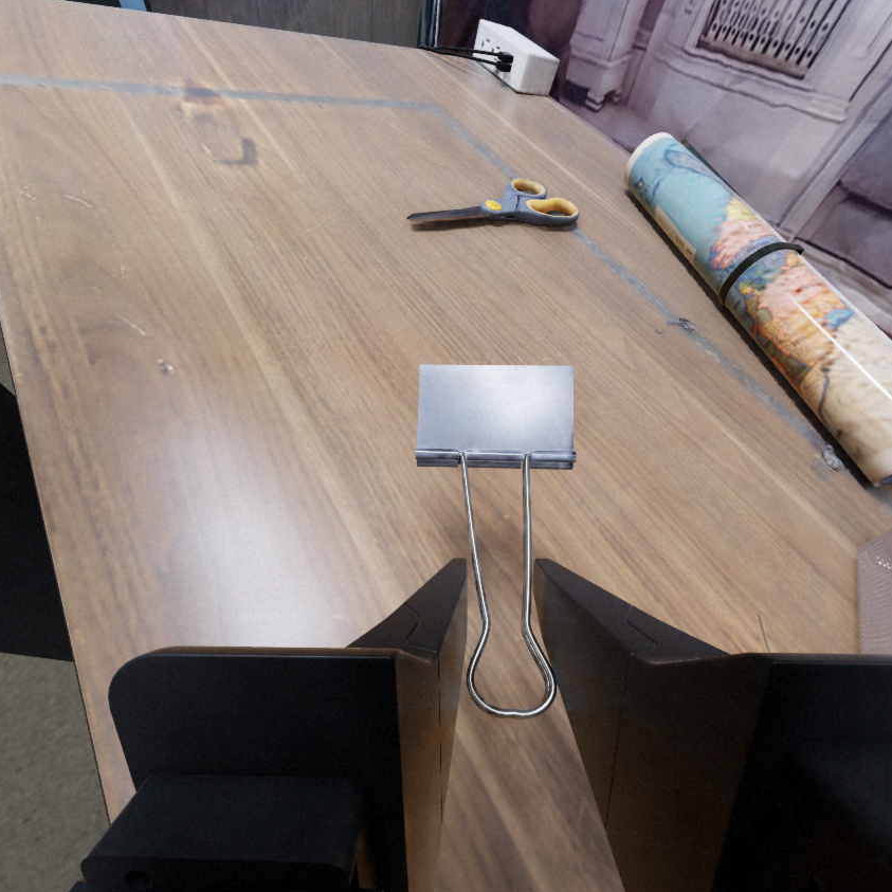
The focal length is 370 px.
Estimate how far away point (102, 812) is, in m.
0.71
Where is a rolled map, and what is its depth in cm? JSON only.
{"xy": [766, 299], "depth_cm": 33.3}
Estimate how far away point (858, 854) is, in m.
0.03
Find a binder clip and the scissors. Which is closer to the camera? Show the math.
Binder clip: pixel (483, 430), depth ≈ 12.1 cm
Scissors: pixel (512, 202), depth ≈ 37.6 cm
Depths: 12.1 < 37.6
Closer: binder clip
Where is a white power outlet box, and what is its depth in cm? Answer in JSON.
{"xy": [531, 75], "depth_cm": 59.2}
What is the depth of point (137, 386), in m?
0.20
